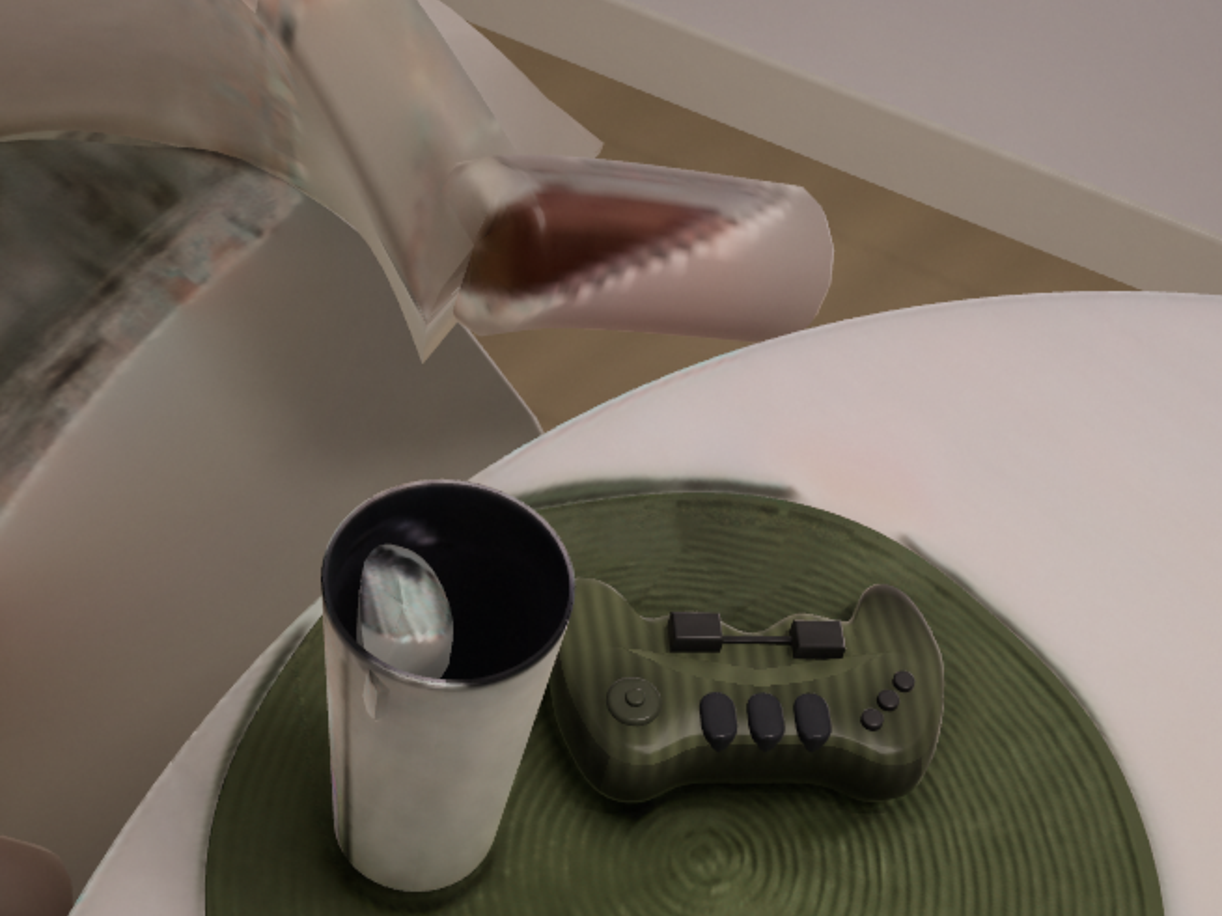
Edge to edge, how wide is the tall white cylinder located at (x=416, y=624)? [cm] roughly 7.4 cm
nearer the camera? the camouflage game controller located at (x=646, y=672) or the tall white cylinder located at (x=416, y=624) the tall white cylinder
